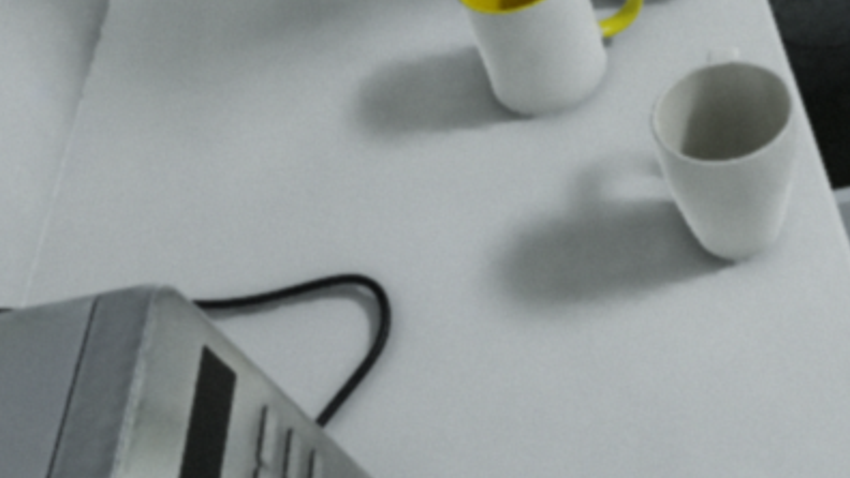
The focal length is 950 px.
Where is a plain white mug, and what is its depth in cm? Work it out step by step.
Location: (698, 138)
Opposite edges: (723, 47), (723, 256)
Apparent span = 256 − 47 = 209 px
Physical span ≈ 11.6 cm
Distance = focal length × physical span / apparent span = 950 × 11.6 / 209 = 52.7 cm
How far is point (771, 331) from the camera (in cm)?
51.9
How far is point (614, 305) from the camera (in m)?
0.560
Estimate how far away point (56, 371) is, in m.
0.315
